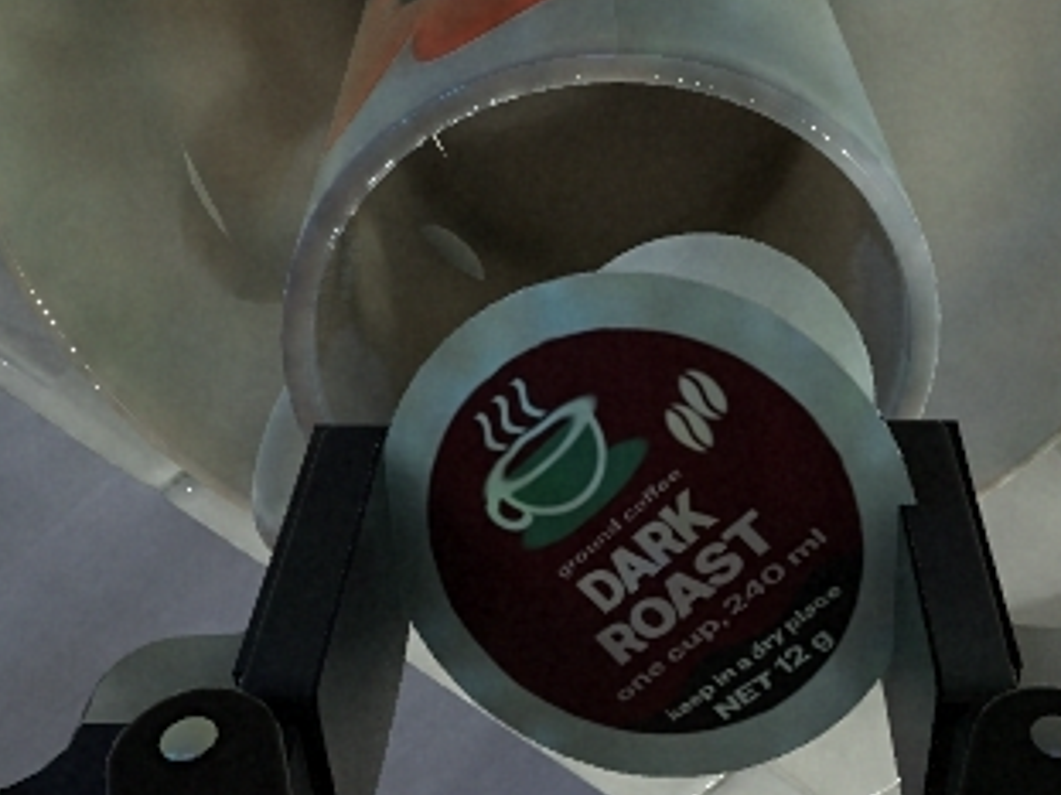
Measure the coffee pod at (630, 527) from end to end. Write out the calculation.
Physical size ≈ 5.0 cm
Opposite edges: (403, 603), (893, 440)
Size in the image = √((893 − 403)² + (603 − 440)²) = 516 px
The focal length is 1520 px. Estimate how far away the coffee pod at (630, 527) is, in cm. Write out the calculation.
Depth = focal length × physical size ÷ size in the image = 1520 × 5.0 ÷ 516 = 14.7 cm
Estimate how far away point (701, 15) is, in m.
0.182
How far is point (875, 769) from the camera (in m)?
0.396
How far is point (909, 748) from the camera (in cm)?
13.0
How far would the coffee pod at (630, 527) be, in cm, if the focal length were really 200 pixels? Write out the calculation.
Depth = focal length × physical size ÷ size in the image = 200 × 5.0 ÷ 516 = 1.9 cm
